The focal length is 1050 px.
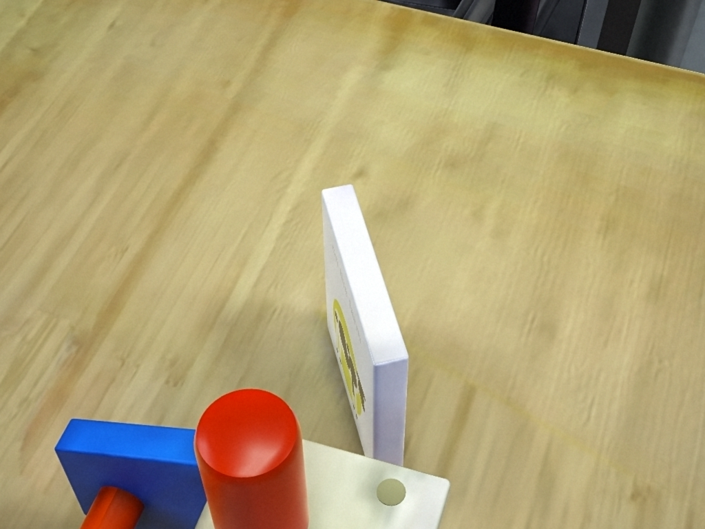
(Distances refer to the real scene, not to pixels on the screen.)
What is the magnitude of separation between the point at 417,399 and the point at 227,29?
0.283 metres

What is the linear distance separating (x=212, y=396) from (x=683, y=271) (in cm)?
24.2

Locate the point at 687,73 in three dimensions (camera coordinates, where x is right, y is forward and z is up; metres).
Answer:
(0.197, 0.615, 0.112)

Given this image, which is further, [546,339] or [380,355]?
[546,339]

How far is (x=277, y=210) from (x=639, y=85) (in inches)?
8.94

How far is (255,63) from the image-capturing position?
62.6 centimetres

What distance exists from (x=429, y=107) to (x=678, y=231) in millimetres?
156

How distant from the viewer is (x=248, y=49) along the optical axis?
633mm

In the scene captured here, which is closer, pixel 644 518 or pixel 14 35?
pixel 644 518

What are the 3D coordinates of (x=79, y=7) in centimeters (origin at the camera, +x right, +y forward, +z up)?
(-17.2, 65.8, 16.1)

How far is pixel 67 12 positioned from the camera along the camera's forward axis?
2.151 feet

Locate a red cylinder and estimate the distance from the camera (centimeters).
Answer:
[248,495], 24.7 centimeters

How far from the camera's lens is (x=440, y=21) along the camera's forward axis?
64.6 centimetres

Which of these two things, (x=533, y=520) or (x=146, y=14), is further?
(x=146, y=14)

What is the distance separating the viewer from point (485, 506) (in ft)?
1.474

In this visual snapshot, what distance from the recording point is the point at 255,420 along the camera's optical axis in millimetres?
250

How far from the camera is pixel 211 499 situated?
0.258 m

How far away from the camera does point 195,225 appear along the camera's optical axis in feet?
1.799
